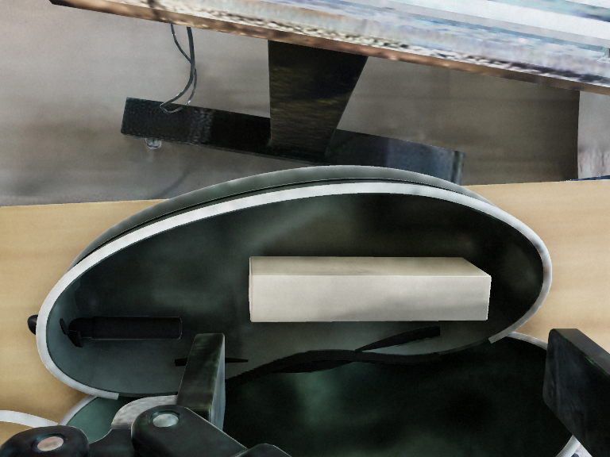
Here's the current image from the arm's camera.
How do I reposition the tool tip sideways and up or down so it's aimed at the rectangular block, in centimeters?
left: 1.2 cm and up: 1.0 cm

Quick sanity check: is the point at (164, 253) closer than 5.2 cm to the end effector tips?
no

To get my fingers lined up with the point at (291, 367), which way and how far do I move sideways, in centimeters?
left: 2.4 cm

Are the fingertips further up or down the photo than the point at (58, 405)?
up

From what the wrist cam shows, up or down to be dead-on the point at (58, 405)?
down

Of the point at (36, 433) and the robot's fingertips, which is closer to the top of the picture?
the robot's fingertips

